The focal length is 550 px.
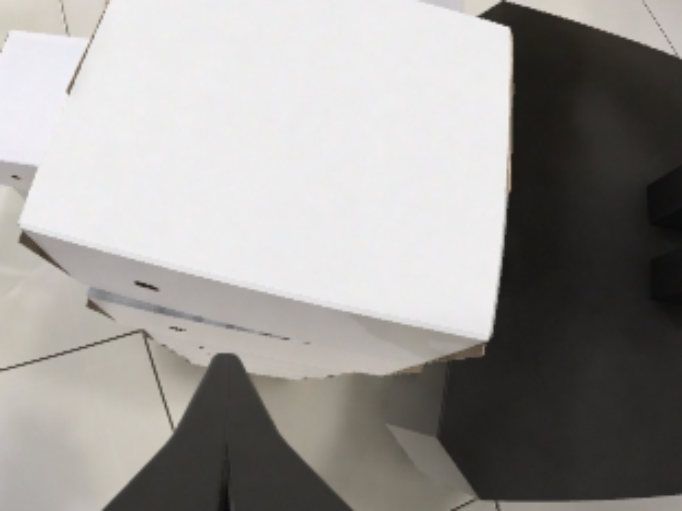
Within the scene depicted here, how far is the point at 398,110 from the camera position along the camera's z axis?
0.538 ft

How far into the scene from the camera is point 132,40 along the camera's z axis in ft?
0.510

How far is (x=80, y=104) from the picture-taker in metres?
0.148

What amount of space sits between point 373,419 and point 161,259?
2.186 ft

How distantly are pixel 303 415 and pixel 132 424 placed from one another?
0.778ft

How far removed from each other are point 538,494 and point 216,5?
56.0 cm

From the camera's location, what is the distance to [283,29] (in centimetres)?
16.5

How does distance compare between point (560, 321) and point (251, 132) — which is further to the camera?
point (560, 321)

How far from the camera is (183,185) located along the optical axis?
148 millimetres

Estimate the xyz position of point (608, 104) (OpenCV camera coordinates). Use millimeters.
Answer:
(362, -186, 656)

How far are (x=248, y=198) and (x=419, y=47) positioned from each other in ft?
0.252

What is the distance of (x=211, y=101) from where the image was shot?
0.508 feet

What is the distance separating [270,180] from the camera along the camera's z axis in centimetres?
15.2

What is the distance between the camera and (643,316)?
23.46 inches

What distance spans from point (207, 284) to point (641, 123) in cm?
70.1

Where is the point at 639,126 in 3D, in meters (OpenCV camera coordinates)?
(0.409, -0.158, 0.657)

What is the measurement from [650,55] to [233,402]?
32.91 inches

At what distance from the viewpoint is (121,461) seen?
68.5cm

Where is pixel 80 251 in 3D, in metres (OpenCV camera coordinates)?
(-0.076, 0.000, 0.147)
